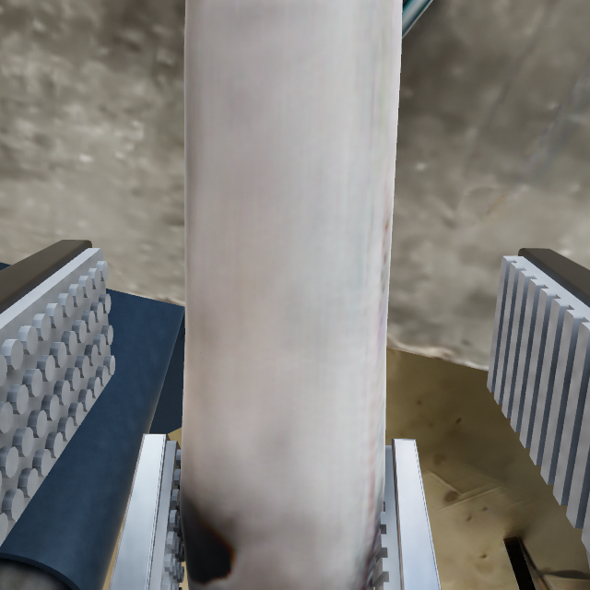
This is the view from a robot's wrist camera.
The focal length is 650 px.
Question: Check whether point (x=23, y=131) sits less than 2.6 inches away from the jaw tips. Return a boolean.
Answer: False

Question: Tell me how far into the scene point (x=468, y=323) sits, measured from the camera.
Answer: 8.1 inches

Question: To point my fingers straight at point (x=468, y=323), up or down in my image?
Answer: Down

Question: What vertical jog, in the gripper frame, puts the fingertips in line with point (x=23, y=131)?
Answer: Up 0.9 inches

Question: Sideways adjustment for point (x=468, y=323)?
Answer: Right 2.1 inches

